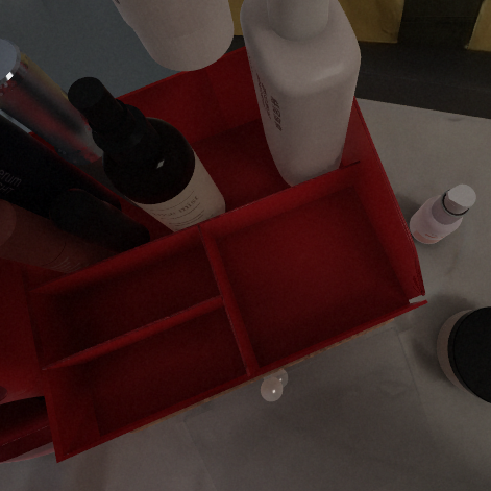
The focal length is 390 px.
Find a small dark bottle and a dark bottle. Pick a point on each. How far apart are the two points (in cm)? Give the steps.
Small dark bottle: pixel (98, 231), depth ≈ 22.1 cm
Dark bottle: pixel (175, 182), depth ≈ 18.9 cm
Difference in the image plane ≈ 5.9 cm
Depth difference = 22.1 - 18.9 = 3.2 cm
Distance = √(difference in the image plane² + depth difference²) = √(5.9² + 3.2²) = 6.7 cm
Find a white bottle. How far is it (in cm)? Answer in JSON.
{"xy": [301, 141], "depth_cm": 21.1}
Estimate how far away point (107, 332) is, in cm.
26.4
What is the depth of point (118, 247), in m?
0.249
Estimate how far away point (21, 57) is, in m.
0.153
